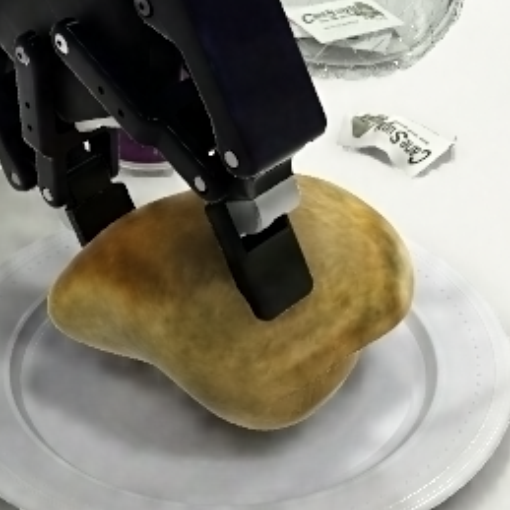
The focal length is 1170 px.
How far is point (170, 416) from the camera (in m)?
0.373
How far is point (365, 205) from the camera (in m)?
0.369
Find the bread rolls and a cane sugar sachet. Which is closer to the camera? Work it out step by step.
Bread rolls: pixel (180, 292), depth ≈ 32.8 cm
Cane sugar sachet: pixel (386, 132), depth ≈ 51.5 cm
Compare the depths: 32.8 < 51.5
Closer: bread rolls
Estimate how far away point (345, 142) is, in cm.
52.6
